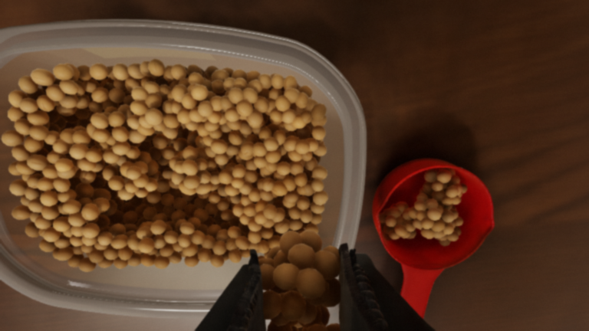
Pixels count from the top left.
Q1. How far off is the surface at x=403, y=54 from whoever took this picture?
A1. Maybe 7.5 inches.

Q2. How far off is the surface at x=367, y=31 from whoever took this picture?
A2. Maybe 7.3 inches.

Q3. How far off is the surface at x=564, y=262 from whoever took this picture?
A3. Maybe 9.1 inches.

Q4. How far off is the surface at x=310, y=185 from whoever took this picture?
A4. Maybe 6.3 inches.

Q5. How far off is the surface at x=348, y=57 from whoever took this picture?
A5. Maybe 7.5 inches.

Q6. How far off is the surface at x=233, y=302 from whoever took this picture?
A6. Maybe 2.7 inches.

